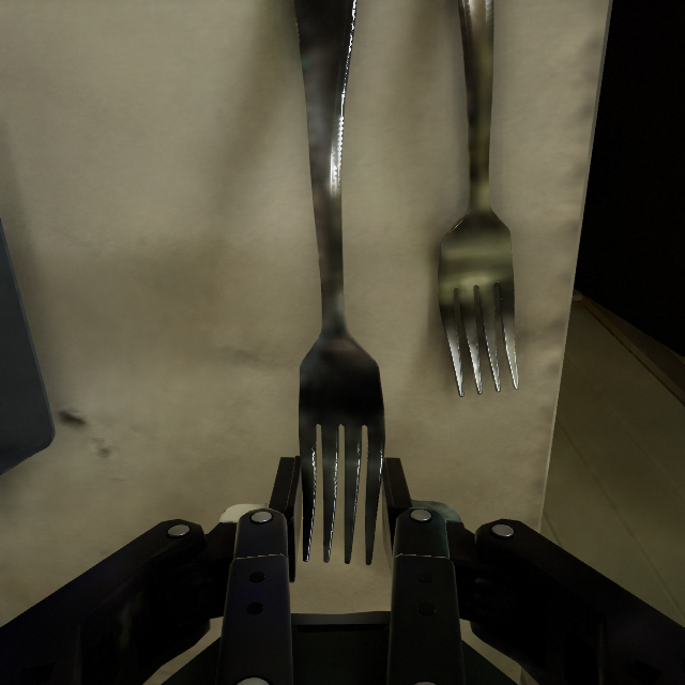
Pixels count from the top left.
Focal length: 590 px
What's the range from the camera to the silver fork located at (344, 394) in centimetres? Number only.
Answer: 18
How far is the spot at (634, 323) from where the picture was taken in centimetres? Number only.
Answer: 91
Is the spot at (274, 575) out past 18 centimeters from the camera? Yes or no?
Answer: no
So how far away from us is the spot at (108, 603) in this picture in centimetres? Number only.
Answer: 11
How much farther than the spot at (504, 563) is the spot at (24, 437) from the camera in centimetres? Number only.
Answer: 8
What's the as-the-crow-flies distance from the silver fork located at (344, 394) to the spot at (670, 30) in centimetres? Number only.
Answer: 72
